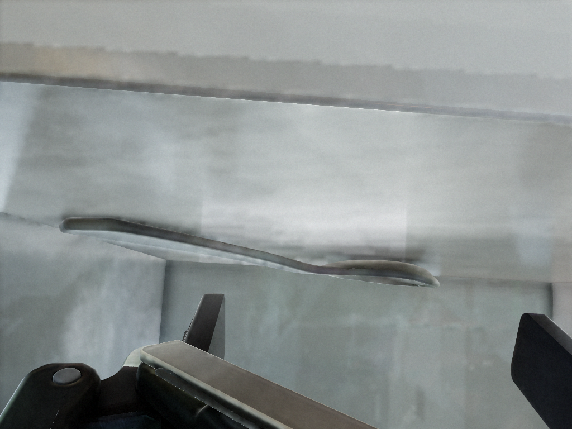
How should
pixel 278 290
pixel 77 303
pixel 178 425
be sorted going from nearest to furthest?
1. pixel 178 425
2. pixel 77 303
3. pixel 278 290

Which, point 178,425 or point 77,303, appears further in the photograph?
point 77,303

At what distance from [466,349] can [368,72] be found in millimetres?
313

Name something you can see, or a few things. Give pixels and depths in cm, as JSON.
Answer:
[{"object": "grey utensil", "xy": [105, 228], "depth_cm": 10.2}]

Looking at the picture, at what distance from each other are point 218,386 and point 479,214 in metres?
0.049

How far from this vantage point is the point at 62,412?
0.089 m

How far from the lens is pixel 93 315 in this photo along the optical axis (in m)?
0.173

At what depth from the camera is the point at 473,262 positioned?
0.179m

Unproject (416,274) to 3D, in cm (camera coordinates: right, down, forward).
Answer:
(4.5, 2.1, 17.9)

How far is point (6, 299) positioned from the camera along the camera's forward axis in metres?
0.112

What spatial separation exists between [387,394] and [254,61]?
1.001 feet

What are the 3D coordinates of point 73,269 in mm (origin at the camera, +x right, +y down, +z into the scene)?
(-62, 16, 152)

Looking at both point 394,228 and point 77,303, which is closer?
point 394,228

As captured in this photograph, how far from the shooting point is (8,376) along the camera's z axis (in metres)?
0.115

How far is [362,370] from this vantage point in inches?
12.17

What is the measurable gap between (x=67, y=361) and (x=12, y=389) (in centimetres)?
3.5

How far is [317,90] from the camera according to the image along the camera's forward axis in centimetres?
3.3

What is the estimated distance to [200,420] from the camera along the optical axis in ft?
0.284
